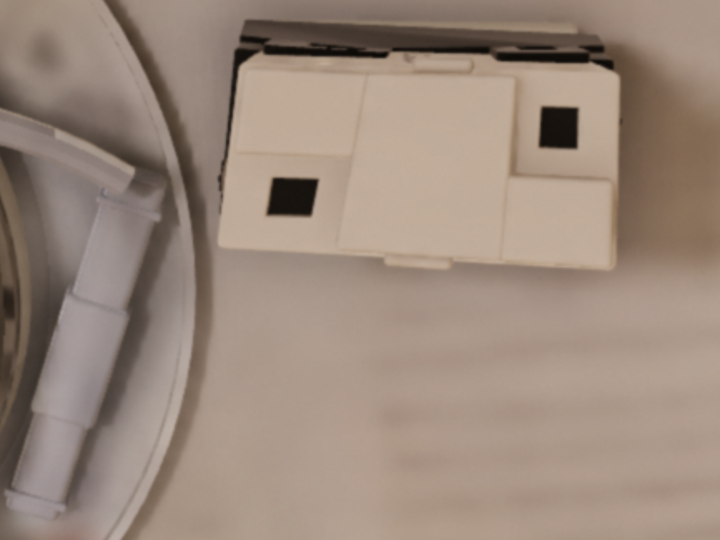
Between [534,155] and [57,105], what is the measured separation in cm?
5.8

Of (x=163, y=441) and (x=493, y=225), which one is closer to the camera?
(x=493, y=225)

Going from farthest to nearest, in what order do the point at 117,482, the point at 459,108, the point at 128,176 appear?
the point at 117,482
the point at 128,176
the point at 459,108

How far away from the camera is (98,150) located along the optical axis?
0.695 feet

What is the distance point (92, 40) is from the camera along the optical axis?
0.716ft

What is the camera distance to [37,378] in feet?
0.752

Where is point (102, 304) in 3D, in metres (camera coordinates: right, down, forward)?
(-0.029, 0.004, 0.223)

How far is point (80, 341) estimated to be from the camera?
224 millimetres

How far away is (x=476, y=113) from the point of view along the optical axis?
0.620 feet

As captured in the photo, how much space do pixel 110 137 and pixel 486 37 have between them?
4.4cm

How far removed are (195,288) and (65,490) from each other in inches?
1.14

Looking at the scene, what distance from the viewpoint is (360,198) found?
191 mm

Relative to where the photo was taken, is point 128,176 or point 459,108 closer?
point 459,108

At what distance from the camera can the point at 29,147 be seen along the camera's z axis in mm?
208

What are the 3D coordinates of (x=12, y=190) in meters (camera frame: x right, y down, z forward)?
(-0.039, -0.009, 0.221)

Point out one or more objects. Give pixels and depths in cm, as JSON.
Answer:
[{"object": "switch module", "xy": [511, 115], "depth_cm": 18.9}]

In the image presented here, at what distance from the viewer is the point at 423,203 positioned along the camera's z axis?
0.192 meters

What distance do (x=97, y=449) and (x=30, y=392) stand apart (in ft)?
0.034
